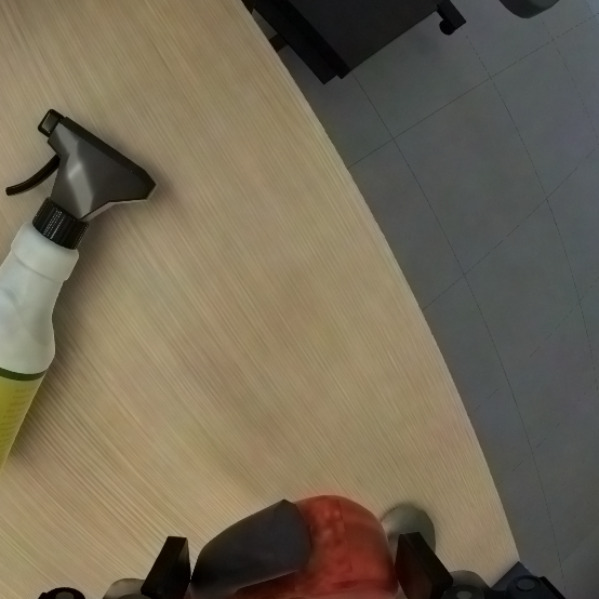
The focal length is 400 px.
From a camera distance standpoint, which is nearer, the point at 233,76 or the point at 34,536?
the point at 233,76

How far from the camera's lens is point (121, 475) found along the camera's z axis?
26.8cm

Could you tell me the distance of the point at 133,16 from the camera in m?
0.207

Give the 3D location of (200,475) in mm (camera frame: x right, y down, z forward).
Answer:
(-73, 136, 283)

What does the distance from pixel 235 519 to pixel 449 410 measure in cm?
20.3

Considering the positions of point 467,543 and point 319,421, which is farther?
point 467,543

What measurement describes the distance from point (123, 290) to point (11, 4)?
23.3 centimetres

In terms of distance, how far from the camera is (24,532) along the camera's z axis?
0.256m

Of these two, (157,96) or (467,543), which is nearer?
(157,96)

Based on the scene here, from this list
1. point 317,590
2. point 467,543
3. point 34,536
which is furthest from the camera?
point 467,543

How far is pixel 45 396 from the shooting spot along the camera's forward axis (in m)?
0.243

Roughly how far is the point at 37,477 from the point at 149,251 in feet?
0.681

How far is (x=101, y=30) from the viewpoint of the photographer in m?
0.204

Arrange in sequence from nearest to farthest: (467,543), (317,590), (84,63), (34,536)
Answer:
(317,590), (84,63), (34,536), (467,543)

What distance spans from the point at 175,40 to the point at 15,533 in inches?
16.70

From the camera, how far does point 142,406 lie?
0.859ft

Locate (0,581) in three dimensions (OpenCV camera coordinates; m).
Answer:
(-0.292, 0.300, 0.259)

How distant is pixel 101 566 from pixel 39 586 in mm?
89

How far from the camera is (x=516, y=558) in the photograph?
430mm

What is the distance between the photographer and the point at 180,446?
10.81 inches

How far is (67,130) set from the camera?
17.7 centimetres

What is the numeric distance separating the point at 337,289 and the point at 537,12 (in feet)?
0.728

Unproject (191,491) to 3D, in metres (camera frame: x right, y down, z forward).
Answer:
(-0.081, 0.152, 0.284)
